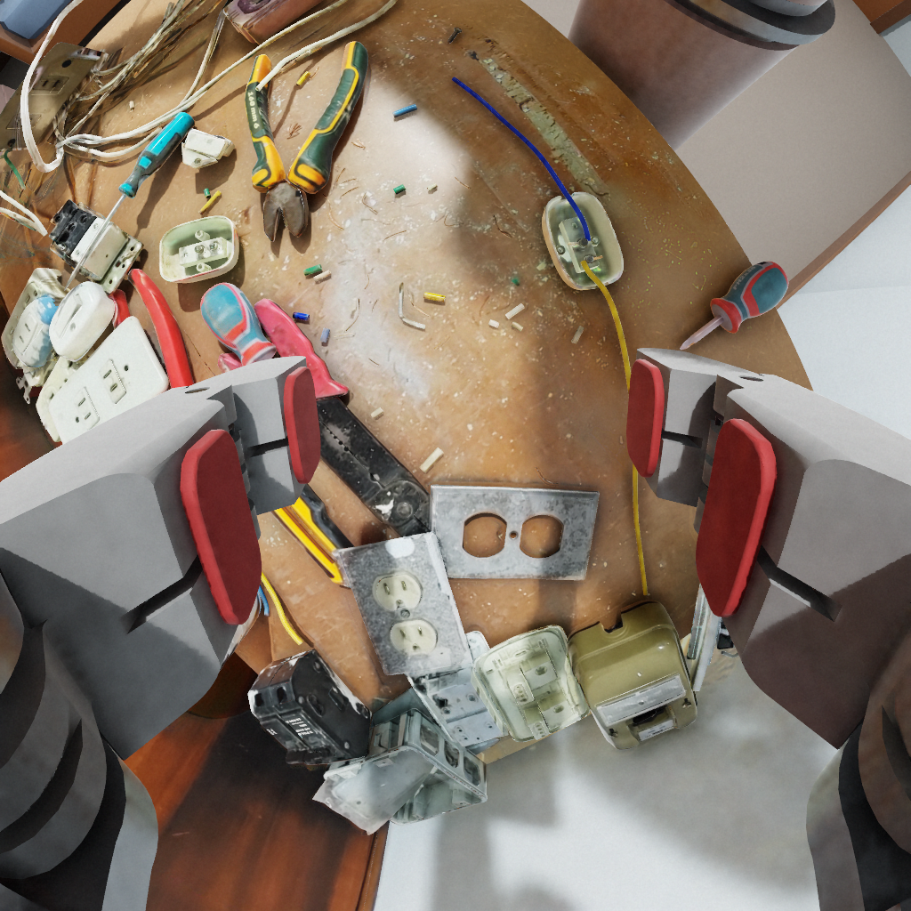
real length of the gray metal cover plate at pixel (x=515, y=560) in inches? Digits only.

4.4

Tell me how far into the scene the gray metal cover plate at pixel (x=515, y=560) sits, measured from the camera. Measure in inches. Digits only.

12.1

